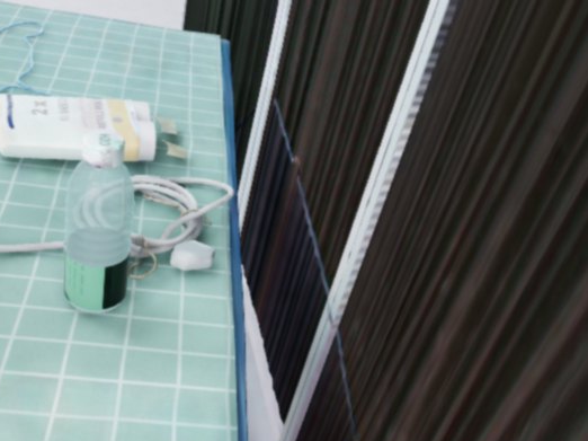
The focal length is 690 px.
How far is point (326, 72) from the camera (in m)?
1.076
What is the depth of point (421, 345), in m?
0.658
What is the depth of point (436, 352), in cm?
62.2
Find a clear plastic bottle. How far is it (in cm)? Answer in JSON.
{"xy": [100, 253], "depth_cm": 58.6}
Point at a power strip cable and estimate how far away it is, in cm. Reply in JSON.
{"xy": [55, 246], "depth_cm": 68.4}
